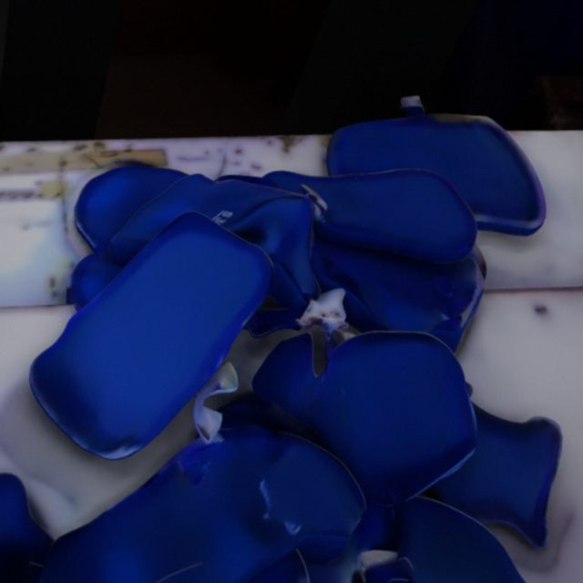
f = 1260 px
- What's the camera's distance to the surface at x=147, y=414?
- It's about 1072 mm away.
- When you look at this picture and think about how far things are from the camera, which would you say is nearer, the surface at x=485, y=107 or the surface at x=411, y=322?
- The surface at x=411, y=322 is the nearer one.
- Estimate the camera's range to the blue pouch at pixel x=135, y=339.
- That's 1108 mm.
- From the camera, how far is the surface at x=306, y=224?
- It's roughly 1212 mm from the lens.
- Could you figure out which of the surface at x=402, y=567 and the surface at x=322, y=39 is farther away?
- I think the surface at x=322, y=39.
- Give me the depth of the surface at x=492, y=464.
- It's about 1158 mm away.
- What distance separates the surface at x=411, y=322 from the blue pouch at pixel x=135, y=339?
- Roughly 265 mm in a straight line.
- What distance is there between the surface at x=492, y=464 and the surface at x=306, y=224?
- The distance is about 285 mm.
